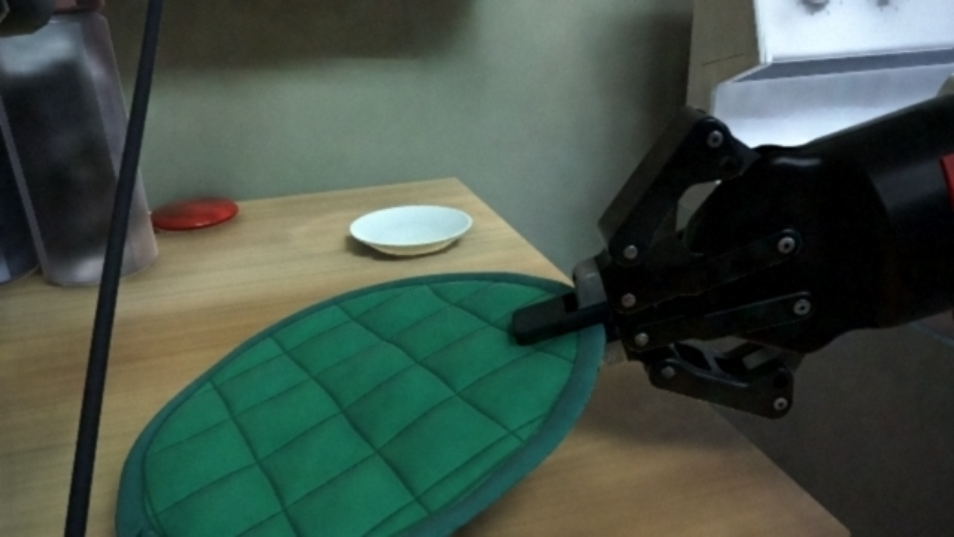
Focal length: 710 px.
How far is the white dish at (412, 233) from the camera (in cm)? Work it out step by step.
True size ≈ 8.9 cm
Edges: (350, 230), (467, 230)
Apparent size = 467 - 350 = 117 px
Distance = focal length · true size / apparent size = 710 · 8.9 / 117 = 54.0 cm
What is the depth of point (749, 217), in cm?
25.1
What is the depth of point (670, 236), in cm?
27.9
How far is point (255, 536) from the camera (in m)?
0.223
